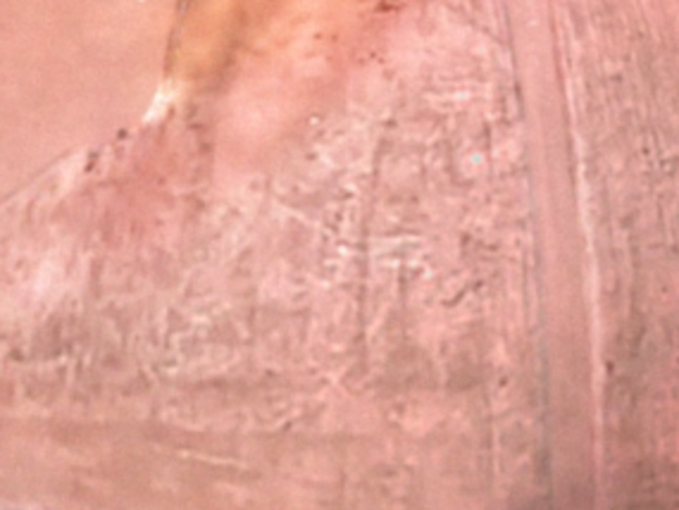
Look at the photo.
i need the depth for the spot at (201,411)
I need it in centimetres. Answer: 14.7
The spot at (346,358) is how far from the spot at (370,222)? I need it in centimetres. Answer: 3.1
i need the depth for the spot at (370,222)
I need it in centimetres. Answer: 15.9
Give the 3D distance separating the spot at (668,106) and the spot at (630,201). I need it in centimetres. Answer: 3.1
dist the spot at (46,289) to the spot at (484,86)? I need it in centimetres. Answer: 11.6
